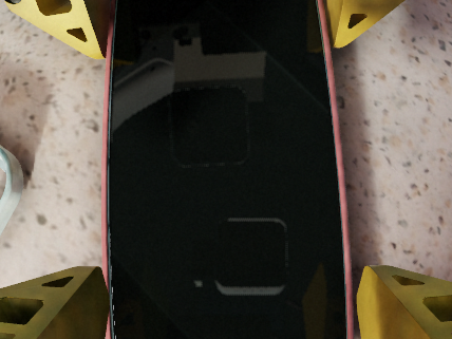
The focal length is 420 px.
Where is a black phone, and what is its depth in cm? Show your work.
Location: (245, 290)
Edges: (107, 195), (338, 184)
Span in the image = sqrt((338 - 107)^2 + (195 - 184)^2) = 231 px
True span: about 7.0 cm
Distance = focal length * true span / span in the image = 420 * 7.0 / 231 = 12.7 cm
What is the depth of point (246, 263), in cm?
12.0
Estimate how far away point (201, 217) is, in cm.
12.2
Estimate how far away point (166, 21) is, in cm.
13.3
